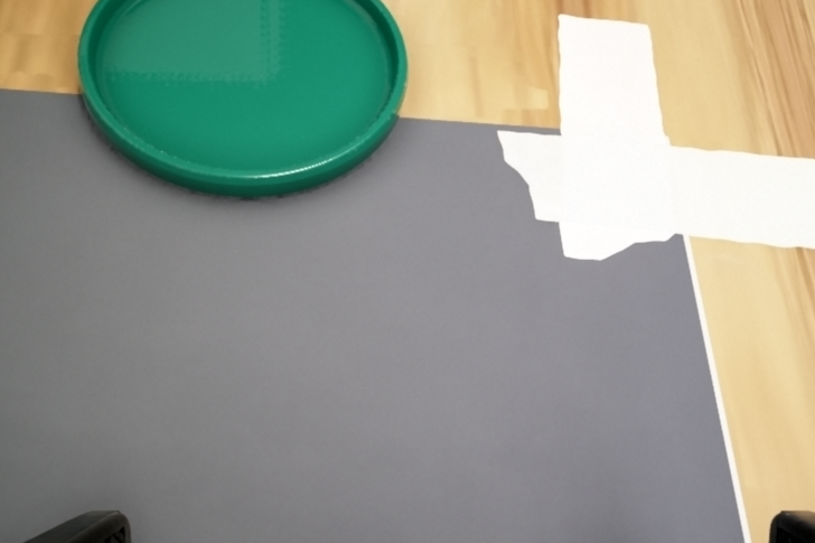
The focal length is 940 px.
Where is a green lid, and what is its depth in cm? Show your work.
Pixel: (333, 81)
Opposite edges: (77, 73), (408, 73)
Apparent size = 408 - 77 = 331 px
True size ~ 8.4 cm
Depth = focal length * true size / apparent size = 940 * 8.4 / 331 = 23.9 cm
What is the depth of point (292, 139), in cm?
24.2
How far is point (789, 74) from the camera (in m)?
0.283
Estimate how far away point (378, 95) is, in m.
0.253
